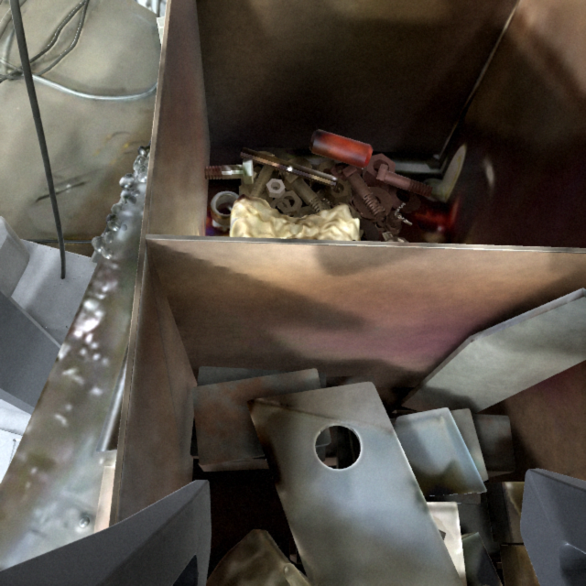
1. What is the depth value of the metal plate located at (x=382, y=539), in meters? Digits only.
0.191
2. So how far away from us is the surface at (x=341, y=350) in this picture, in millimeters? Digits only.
228
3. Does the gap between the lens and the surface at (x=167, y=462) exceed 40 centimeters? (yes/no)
no
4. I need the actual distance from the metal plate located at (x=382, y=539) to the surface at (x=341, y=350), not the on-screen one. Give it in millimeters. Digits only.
74
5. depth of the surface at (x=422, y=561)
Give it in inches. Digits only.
7.4
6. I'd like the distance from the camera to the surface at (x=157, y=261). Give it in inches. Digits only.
6.0
